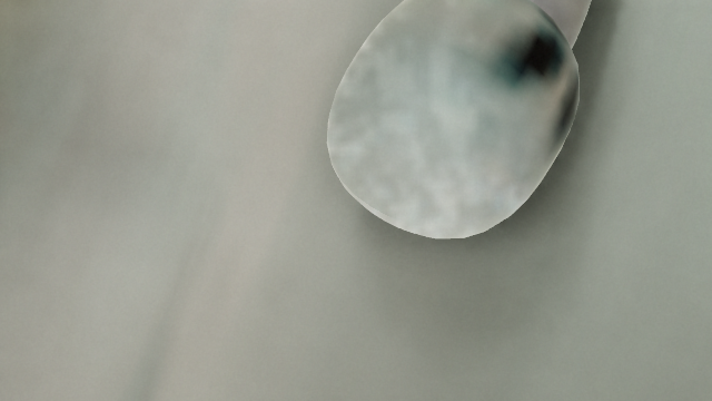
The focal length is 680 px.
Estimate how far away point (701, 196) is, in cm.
19.4
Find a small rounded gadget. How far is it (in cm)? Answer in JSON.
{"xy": [480, 134], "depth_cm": 14.3}
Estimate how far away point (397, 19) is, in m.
0.153
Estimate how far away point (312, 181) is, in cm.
19.6
